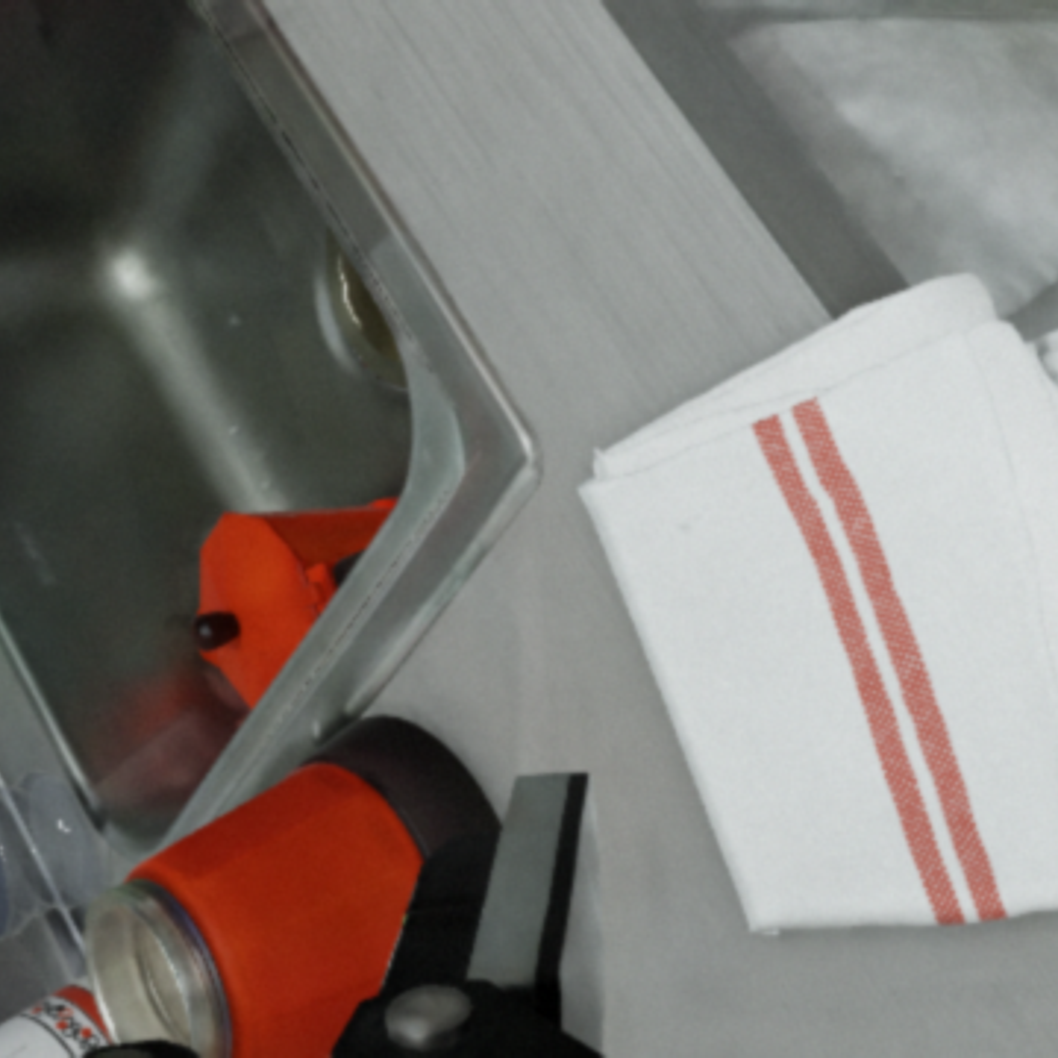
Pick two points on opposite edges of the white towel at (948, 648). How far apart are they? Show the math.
True span ~ 15.6 cm
Edges: (828, 326), (1047, 910)
Span in pixels = sqrt((1047 - 828)**2 + (910 - 326)**2) = 624 px
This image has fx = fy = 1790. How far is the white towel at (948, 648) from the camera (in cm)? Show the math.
Depth = focal length * true span / span in pixels = 1790 * 15.6 / 624 = 44.8 cm
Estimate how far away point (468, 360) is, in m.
0.57
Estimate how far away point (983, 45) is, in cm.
61.2
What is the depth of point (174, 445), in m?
0.99
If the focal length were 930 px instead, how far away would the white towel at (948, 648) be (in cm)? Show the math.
Depth = focal length * true span / span in pixels = 930 * 15.6 / 624 = 23.2 cm
